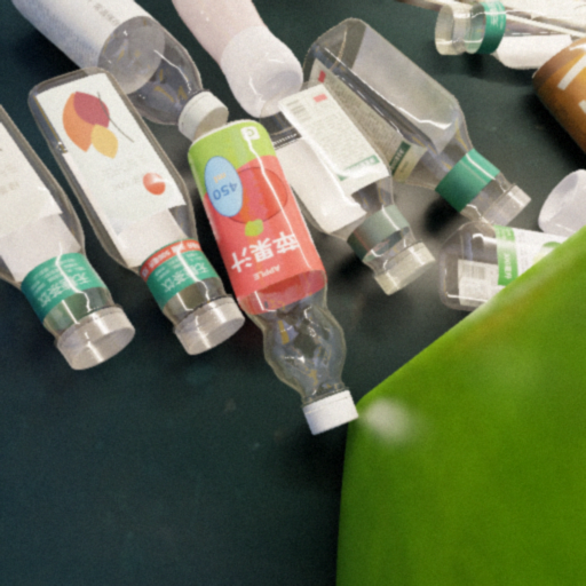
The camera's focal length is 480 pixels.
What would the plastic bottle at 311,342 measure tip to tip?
About 18.4 cm
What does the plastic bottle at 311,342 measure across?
About 5.6 cm
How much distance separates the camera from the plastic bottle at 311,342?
About 27.7 cm
